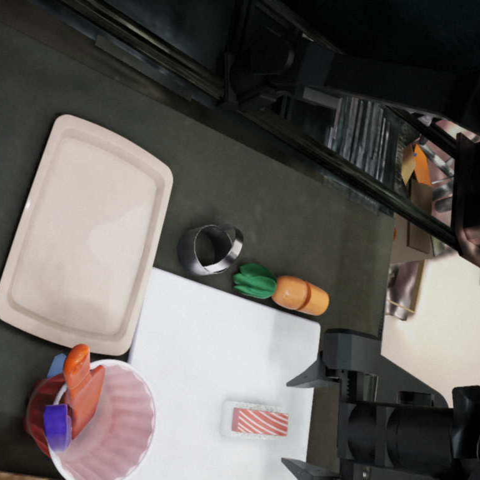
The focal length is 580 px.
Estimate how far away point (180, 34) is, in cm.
70.9
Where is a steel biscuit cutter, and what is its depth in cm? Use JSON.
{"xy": [223, 245], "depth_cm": 67.6}
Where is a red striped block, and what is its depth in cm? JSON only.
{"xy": [259, 419], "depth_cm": 64.1}
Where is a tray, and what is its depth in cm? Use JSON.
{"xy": [87, 207], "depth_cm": 59.6}
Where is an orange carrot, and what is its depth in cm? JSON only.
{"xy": [294, 287], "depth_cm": 70.7}
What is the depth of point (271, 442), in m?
0.691
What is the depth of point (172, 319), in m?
0.633
